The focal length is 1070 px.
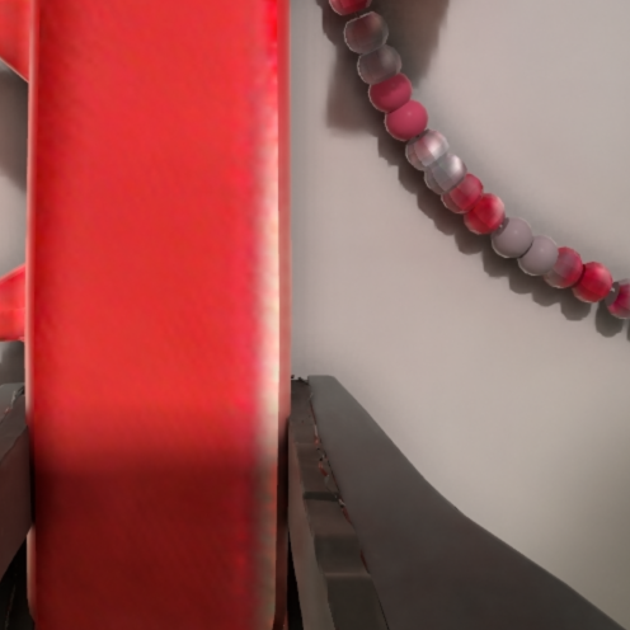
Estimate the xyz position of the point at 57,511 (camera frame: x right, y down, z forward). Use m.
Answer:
(-0.022, 0.017, 0.090)

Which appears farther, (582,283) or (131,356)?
(582,283)

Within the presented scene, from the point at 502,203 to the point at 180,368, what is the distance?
4.0 cm

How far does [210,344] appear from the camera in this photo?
87 mm

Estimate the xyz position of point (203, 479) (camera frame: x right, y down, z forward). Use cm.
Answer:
(-0.9, 1.4, 9.0)

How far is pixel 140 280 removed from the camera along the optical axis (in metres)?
0.086

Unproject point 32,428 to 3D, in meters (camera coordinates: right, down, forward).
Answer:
(-0.024, 0.009, 0.088)

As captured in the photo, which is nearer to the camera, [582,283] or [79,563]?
[79,563]

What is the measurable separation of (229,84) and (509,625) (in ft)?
0.154

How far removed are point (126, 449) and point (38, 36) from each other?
0.034 meters

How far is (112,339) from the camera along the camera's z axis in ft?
0.285

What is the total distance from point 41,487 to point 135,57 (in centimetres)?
3.6

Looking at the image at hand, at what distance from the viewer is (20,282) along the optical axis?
93mm

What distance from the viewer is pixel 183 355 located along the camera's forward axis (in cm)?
8.8

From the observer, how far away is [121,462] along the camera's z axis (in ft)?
0.293

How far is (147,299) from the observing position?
0.087 metres

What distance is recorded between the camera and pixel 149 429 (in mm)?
89

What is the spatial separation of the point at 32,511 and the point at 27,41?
3.9 cm

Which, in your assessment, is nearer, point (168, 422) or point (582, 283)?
point (168, 422)

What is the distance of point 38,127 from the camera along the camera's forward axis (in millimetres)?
84
